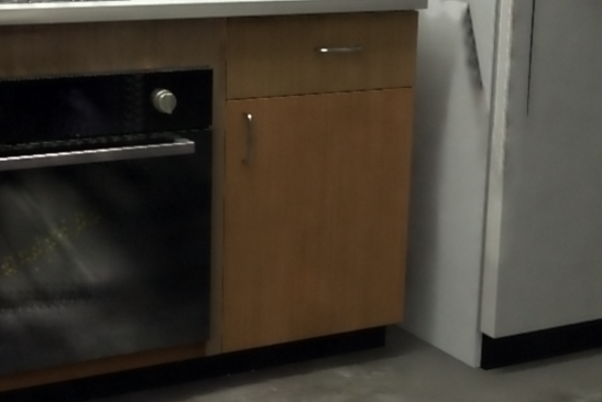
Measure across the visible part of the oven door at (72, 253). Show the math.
Physical size ~ 46.8 cm
Opposite edges: (63, 139), (81, 361)
Size in pixels = sqrt((81 - 63)**2 + (361 - 139)**2) = 223 px
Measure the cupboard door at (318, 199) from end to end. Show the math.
Physical size ~ 56.6 cm
Opposite edges: (316, 336), (320, 92)
Size in pixels = sqrt((320 - 316)**2 + (336 - 92)**2) = 244 px
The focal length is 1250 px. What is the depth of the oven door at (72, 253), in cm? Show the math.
Distance = focal length * physical size / size in pixels = 1250 * 46.8 / 223 = 262.3 cm
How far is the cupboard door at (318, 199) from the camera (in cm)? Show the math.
Distance = focal length * physical size / size in pixels = 1250 * 56.6 / 244 = 290.0 cm
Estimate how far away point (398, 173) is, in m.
2.870
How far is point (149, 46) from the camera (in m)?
2.513
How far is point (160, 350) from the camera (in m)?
2.680
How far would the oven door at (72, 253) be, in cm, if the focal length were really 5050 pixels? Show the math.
Distance = focal length * physical size / size in pixels = 5050 * 46.8 / 223 = 1059.8 cm
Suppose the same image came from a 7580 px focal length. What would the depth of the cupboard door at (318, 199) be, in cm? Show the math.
Distance = focal length * physical size / size in pixels = 7580 * 56.6 / 244 = 1758.3 cm
